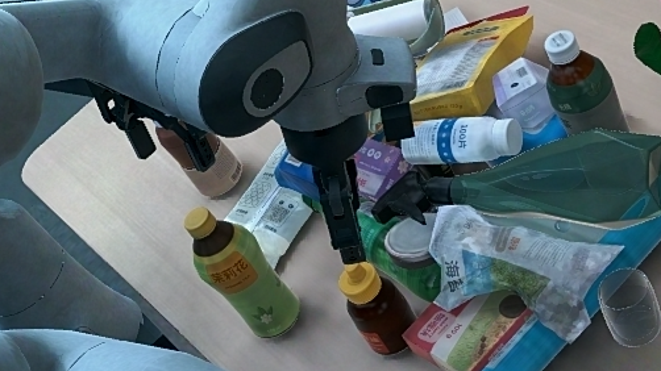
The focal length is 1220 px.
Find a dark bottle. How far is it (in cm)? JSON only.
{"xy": [378, 315], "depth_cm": 124.0}
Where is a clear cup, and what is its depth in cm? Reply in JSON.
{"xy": [639, 325], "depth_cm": 114.0}
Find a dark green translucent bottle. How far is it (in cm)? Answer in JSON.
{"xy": [626, 178], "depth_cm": 115.0}
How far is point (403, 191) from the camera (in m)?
1.324
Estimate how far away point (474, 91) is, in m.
1.330
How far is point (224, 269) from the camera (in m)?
1.284
